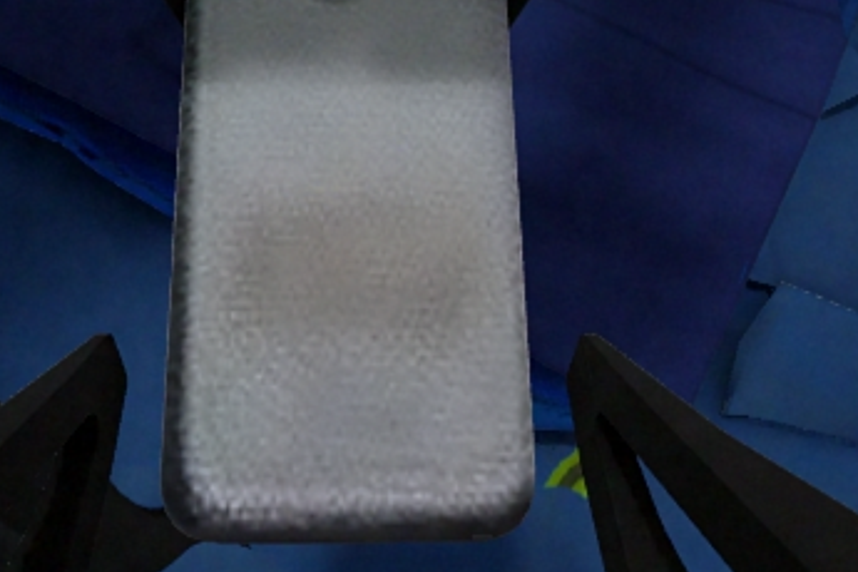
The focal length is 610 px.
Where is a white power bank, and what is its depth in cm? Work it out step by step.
Pixel: (401, 128)
Opposite edges: (176, 186), (517, 186)
Size in the image = 517 - 176 = 341 px
Real size ≈ 6.8 cm
Depth = focal length × real size / size in the image = 610 × 6.8 / 341 = 12.2 cm
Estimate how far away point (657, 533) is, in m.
0.10
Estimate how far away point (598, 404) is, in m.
0.11
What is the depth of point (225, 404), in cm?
11.3
